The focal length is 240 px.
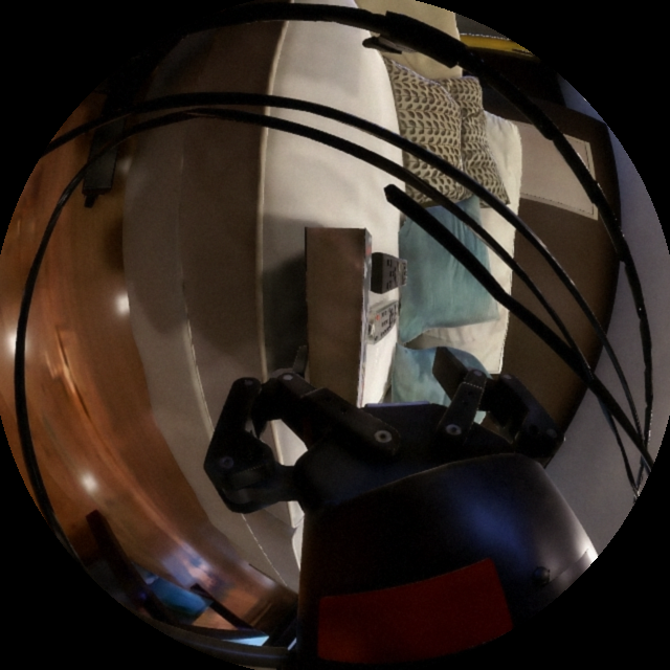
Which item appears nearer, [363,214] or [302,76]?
[302,76]

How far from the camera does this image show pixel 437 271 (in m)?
0.480

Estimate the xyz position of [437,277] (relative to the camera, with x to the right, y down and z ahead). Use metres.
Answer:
(0.228, -0.127, 0.486)

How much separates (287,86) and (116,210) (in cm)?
47.5

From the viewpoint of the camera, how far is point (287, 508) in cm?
26.5

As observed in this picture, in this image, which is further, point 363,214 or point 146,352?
point 146,352

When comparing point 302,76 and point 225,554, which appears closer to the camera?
point 302,76

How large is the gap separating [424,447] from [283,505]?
0.296m

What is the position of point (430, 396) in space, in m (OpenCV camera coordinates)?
(0.258, 0.165, 0.590)

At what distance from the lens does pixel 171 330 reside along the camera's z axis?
26.8cm

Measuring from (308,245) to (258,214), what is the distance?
0.065 metres

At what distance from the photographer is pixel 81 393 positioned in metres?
0.290

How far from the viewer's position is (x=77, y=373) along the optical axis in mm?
284

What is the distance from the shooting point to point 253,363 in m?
0.189

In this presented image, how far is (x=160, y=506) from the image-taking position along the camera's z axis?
46.5cm

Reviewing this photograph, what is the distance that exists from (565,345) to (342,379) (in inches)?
4.58

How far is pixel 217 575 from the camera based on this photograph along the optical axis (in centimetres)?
64.8
